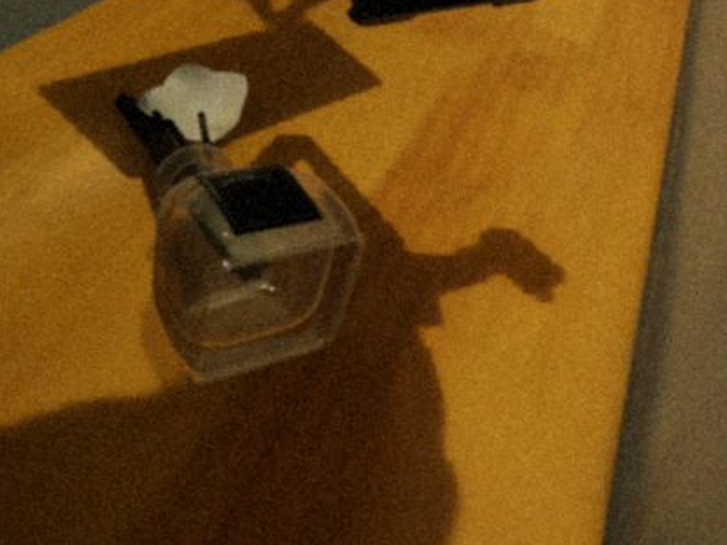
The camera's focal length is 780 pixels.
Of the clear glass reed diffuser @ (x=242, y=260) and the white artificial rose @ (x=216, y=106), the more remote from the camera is the white artificial rose.
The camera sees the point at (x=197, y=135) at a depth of 13 in.
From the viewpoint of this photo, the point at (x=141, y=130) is 12 in away.
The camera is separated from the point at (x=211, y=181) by 9 in.
